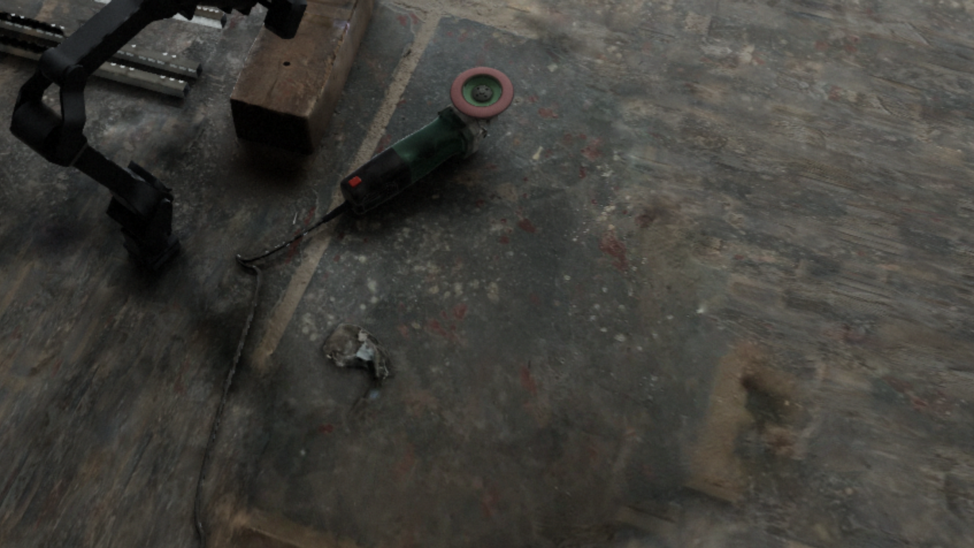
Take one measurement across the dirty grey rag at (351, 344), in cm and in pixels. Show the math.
Physical size ≈ 10.7 cm
Opposite edges: (331, 332), (389, 367)
Apparent size = √((389 - 331)² + (367 - 332)²) = 68 px
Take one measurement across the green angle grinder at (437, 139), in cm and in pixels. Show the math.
Physical size ≈ 33.4 cm
Opposite edges: (356, 212), (507, 77)
Apparent size = √((507 - 356)² + (212 - 77)²) = 203 px
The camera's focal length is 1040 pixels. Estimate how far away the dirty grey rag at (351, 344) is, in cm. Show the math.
Depth = focal length × physical size / apparent size = 1040 × 10.7 / 68 = 163.6 cm
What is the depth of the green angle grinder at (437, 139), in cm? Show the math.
Depth = focal length × physical size / apparent size = 1040 × 33.4 / 203 = 171.1 cm
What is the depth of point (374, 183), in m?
1.671
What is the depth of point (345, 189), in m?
1.674
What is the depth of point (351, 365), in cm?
158.7
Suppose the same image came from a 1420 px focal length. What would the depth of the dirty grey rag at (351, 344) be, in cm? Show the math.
Depth = focal length × physical size / apparent size = 1420 × 10.7 / 68 = 223.4 cm
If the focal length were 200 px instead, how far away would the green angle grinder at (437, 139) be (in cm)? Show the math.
Depth = focal length × physical size / apparent size = 200 × 33.4 / 203 = 32.9 cm
